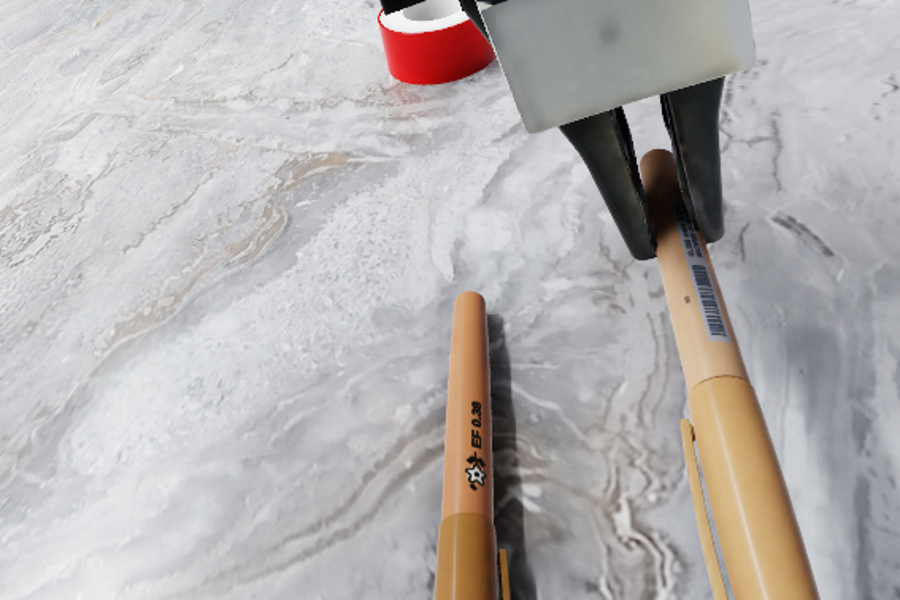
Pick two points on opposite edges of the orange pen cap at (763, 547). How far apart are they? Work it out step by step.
True size ≈ 1.6 cm
Edge pixels: (706, 563), (803, 537)
Size in the image = √((803 - 706)² + (563 - 537)²) = 100 px
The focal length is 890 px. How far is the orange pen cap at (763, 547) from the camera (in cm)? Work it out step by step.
Distance = focal length · true size / size in the image = 890 · 1.6 / 100 = 14.2 cm
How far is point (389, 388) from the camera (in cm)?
24.9
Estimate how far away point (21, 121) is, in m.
0.450
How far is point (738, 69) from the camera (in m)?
0.112
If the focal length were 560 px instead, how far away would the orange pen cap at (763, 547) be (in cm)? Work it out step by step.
Distance = focal length · true size / size in the image = 560 · 1.6 / 100 = 9.0 cm
